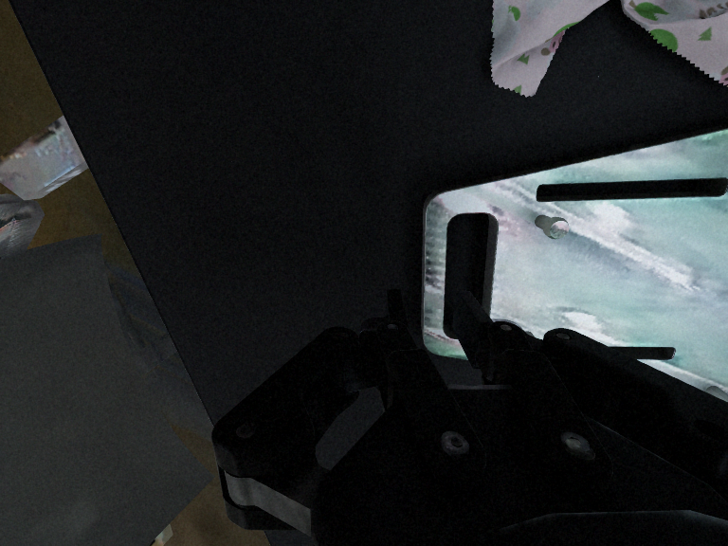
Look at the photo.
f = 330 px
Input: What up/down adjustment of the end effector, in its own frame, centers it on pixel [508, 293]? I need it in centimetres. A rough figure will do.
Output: down: 1 centimetre
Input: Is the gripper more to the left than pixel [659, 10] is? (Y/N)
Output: Y
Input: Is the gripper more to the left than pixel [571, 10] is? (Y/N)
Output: Y
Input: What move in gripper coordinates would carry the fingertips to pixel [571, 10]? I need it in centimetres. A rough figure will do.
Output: right: 7 centimetres, up: 14 centimetres, forward: 5 centimetres
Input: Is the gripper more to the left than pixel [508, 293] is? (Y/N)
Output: Y
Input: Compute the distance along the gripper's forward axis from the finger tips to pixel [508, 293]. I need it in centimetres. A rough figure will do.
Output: 5 centimetres
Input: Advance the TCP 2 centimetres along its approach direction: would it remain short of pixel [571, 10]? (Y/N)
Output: Y
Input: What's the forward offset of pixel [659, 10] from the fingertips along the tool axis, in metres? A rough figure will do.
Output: 0.05 metres
